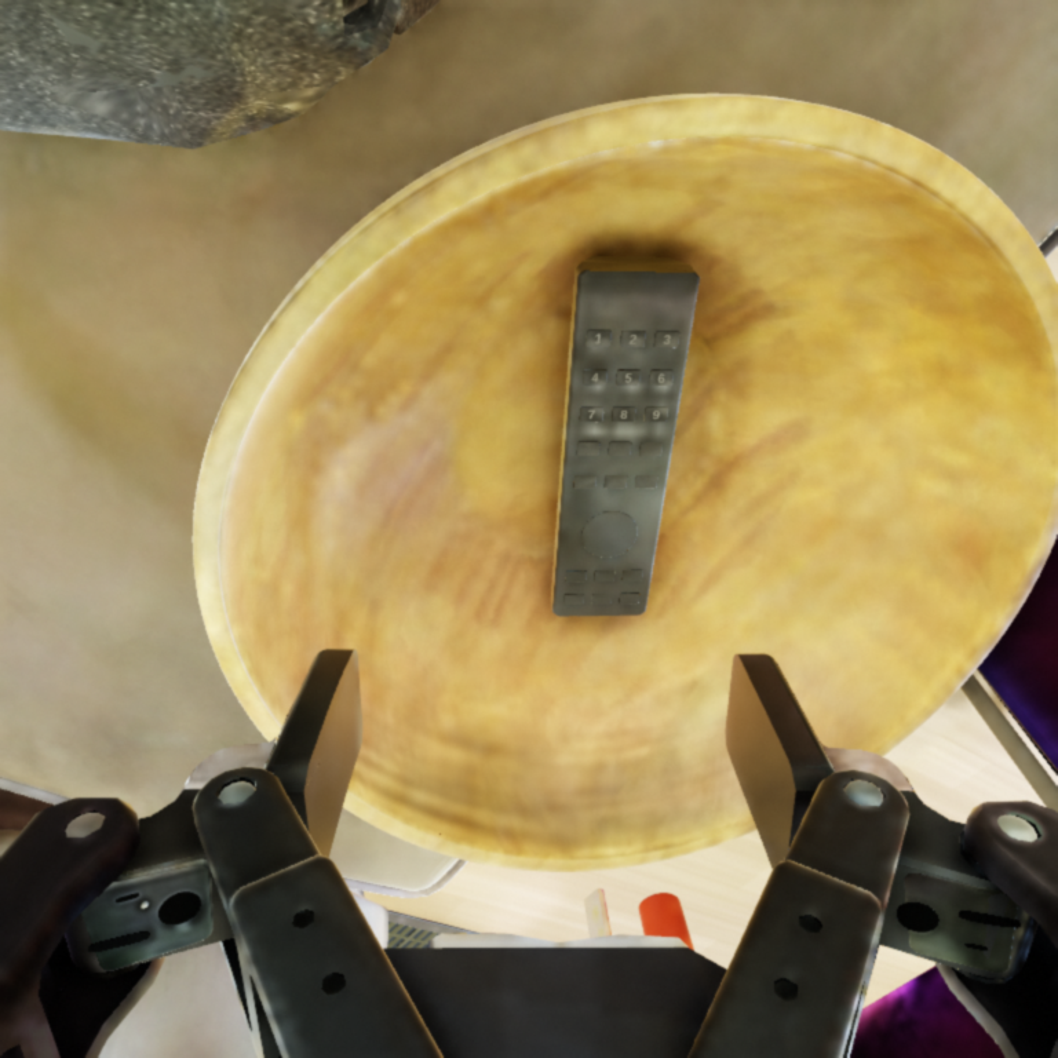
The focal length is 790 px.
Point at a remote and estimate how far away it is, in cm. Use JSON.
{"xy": [613, 546], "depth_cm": 33.8}
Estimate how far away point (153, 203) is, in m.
0.289
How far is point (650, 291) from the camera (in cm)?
27.7
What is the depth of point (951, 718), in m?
1.303
